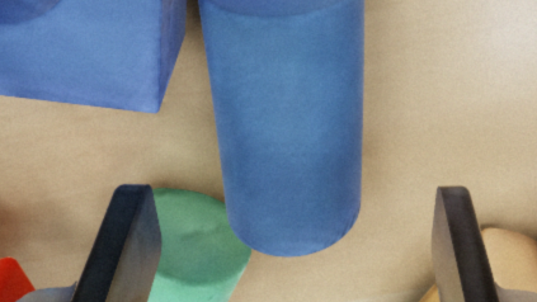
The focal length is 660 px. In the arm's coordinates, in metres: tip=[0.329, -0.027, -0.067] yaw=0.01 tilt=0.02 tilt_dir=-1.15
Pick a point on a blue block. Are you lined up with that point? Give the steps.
Blue block: at (283, 85)
Spot straight below the gripper: (297, 160)
Gap right in the picture: about -0.003 m
Gap up in the picture: about 0.023 m
Picture right, in the arm's axes = (cos(yaw), sin(yaw)) = (cos(0.01), sin(0.01)) = (1.000, 0.010)
Picture up, in the arm's axes = (-sin(yaw), cos(yaw)) = (-0.010, 1.000)
Move = gap right * picture right + gap up * picture up = -0.003 * (1.000, 0.010) + 0.023 * (-0.010, 1.000) = (-0.003, 0.023) m
Target = tip + move = (0.329, -0.027) + (-0.003, 0.023) = (0.326, -0.004) m
Distance to move = sqrt((-0.003)^2 + 0.023^2) = 0.023 m
Lined up (within 0.02 m)? 0.023 >= 0.02, so no
